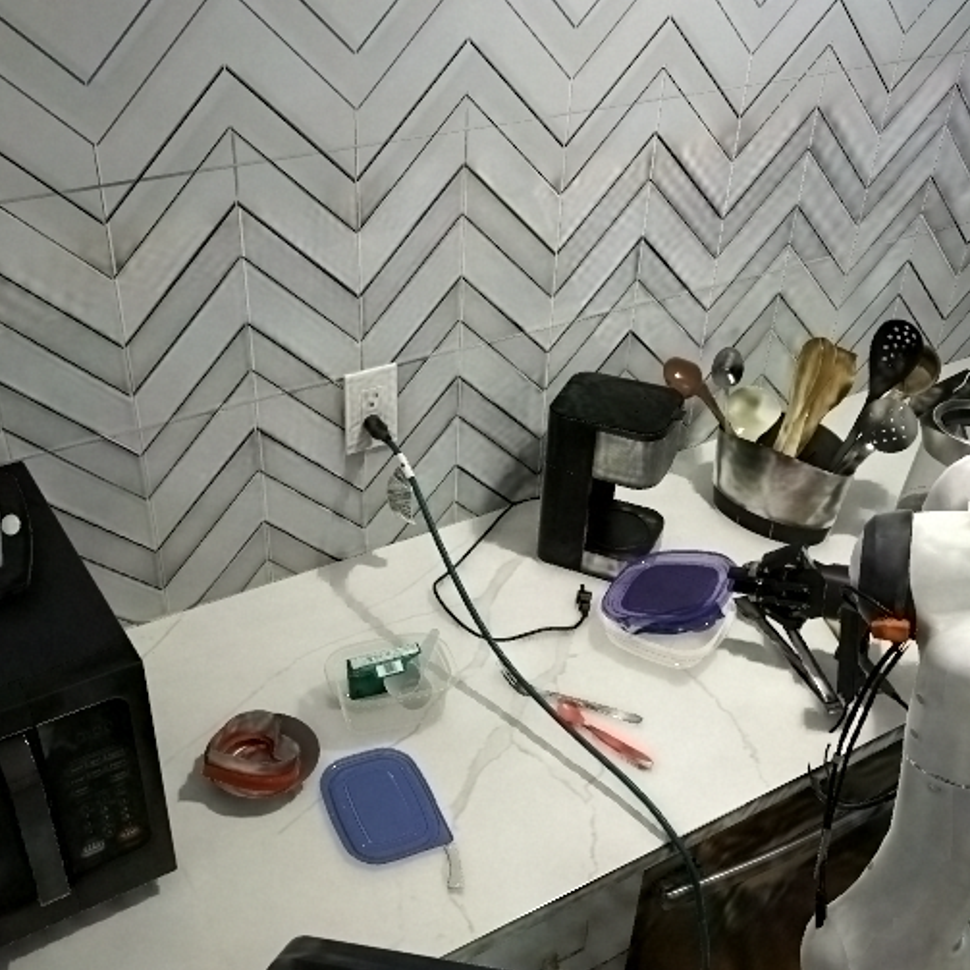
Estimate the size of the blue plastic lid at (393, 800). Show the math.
True size ≈ 12.0 cm
Opposite edges: (331, 822), (431, 788)
Size in pixels = √((431 − 331)² + (822 − 788)²) = 106 px
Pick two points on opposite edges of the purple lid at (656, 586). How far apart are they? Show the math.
True size ≈ 17.0 cm
Opposite edges: (611, 582), (732, 594)
Size in pixels = √((732 − 611)² + (594 − 582)²) = 122 px
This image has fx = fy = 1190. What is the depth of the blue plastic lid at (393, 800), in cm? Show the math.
Distance from the camera = focal length × true size ÷ size in pixels = 1190 × 12.0 ÷ 106 = 134.7 cm
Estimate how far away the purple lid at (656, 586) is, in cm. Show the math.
Distance from the camera = focal length × true size ÷ size in pixels = 1190 × 17.0 ÷ 122 = 165.8 cm
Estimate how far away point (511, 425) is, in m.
1.762
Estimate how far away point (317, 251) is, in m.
1.433
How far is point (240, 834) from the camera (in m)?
1.329
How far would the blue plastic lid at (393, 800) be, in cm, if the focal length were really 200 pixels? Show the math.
Distance from the camera = focal length × true size ÷ size in pixels = 200 × 12.0 ÷ 106 = 22.6 cm
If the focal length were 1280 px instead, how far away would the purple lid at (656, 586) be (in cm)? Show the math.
Distance from the camera = focal length × true size ÷ size in pixels = 1280 × 17.0 ÷ 122 = 178.4 cm
